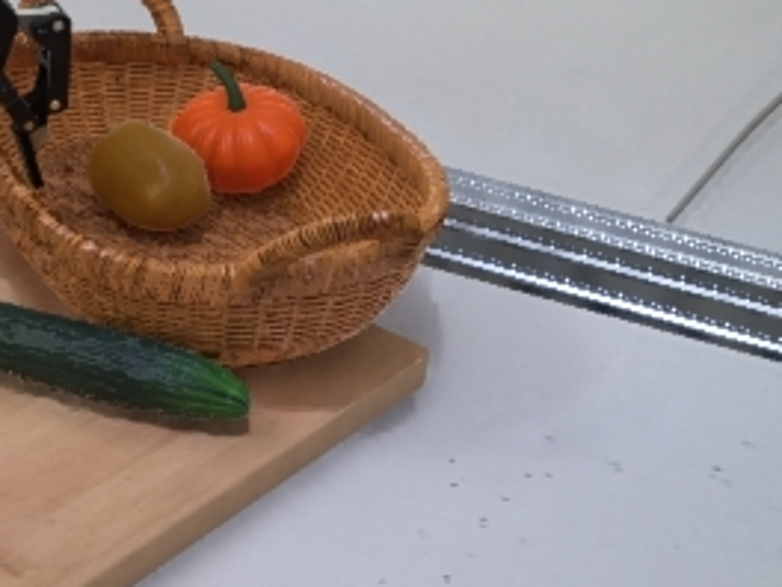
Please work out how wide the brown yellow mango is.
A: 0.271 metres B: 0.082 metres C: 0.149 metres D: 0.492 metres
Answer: B
